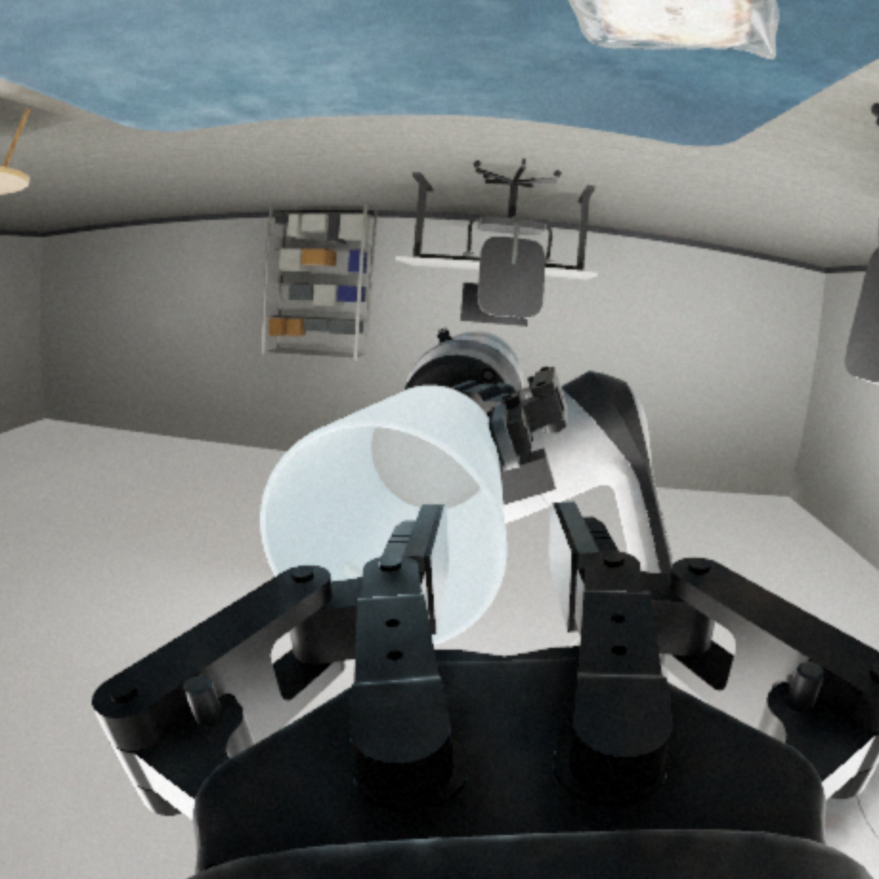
How far ahead along the tool axis is the clear bag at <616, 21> from the TCP (centimetres)?
16.2
How far forward must the end effector still travel before its fingertips come level with the point at <620, 54> (centimetres)?
24.8
In gripper coordinates, how is the point at <786, 25> offset from the fingertips (centimetres)? Positive means right and down and forward.
18.5, -26.1, 14.5
Up or down from the gripper's aim in the wrist cam: how far to the clear bag (centimetres)? Count down as positive.
-24.9
The clear bag on the left side of the tool? Answer yes or no.
no
